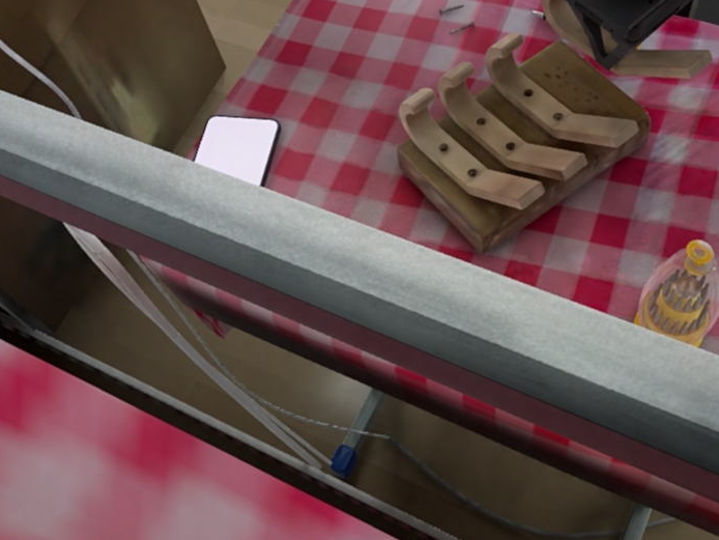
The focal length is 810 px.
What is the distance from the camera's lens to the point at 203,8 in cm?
203.9

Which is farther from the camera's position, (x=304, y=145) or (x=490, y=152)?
(x=304, y=145)

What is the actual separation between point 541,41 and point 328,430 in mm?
868

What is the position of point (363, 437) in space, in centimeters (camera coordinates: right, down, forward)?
(0.6, 29.5, 141.4)

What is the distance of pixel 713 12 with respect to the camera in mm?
1478

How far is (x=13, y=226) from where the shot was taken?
145.7 cm

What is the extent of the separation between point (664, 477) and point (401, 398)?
0.364 m

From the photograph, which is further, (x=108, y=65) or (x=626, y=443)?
(x=108, y=65)

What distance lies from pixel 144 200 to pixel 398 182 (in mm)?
317

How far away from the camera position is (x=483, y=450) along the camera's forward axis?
140.9cm

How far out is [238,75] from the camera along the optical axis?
1.915 meters

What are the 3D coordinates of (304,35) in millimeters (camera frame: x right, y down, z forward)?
(-59, -247, 862)

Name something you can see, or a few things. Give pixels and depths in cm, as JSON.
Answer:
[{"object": "brown wooden block", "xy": [543, 154], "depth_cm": 66.4}]

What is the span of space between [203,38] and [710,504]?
1515mm

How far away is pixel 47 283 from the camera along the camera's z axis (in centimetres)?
158.2

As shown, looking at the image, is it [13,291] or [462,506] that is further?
[13,291]

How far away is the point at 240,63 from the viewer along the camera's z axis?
6.337 ft

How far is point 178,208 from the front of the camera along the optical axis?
0.484m
